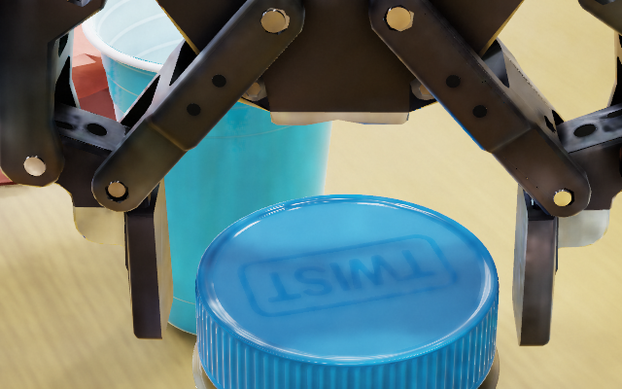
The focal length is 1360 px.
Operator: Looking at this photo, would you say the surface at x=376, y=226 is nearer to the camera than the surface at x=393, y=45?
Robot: no
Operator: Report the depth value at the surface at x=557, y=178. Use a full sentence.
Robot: From the viewpoint of this photo, the surface at x=557, y=178 is 298 millimeters away.
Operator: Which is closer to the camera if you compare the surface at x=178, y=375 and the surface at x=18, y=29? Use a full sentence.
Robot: Of the surface at x=178, y=375 and the surface at x=18, y=29, nearest the camera position is the surface at x=18, y=29.
